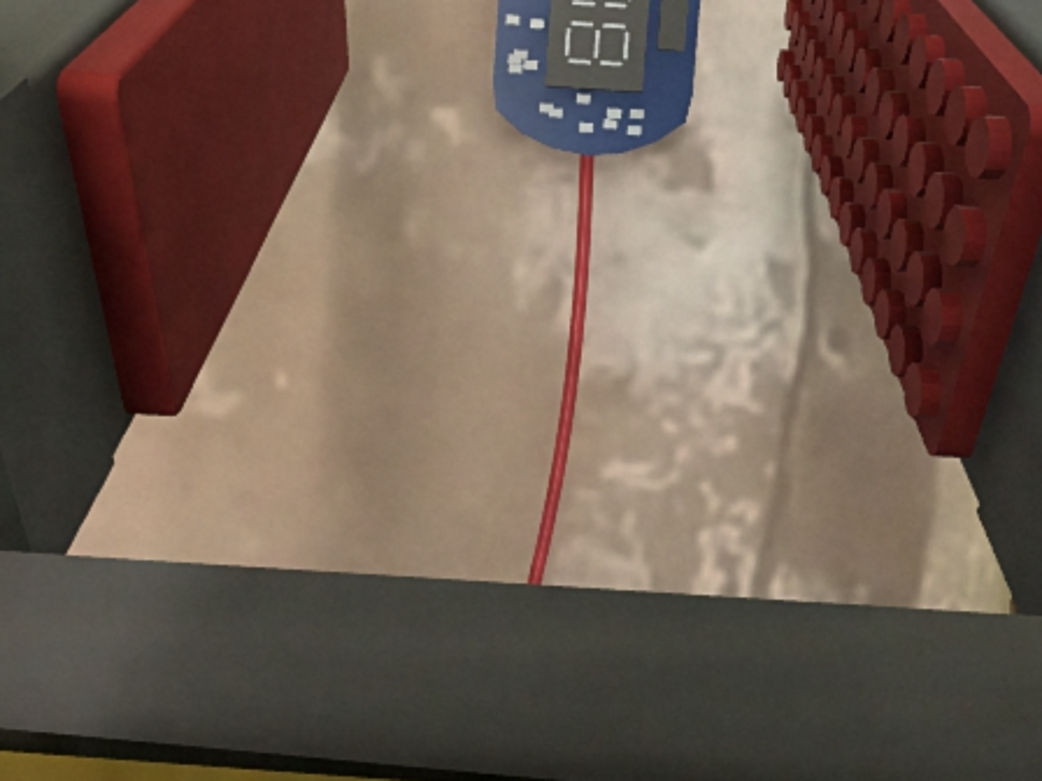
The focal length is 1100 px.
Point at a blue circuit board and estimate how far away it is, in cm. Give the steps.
Pixel: (619, 38)
Edges: (498, 10), (697, 26)
Size in the image = √((697 − 498)² + (26 − 10)²) = 200 px
True size ≈ 2.3 cm
Depth = focal length × true size / size in the image = 1100 × 2.3 / 200 = 12.7 cm
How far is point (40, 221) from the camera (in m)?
0.05
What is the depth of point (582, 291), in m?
0.13
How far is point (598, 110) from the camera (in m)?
0.13
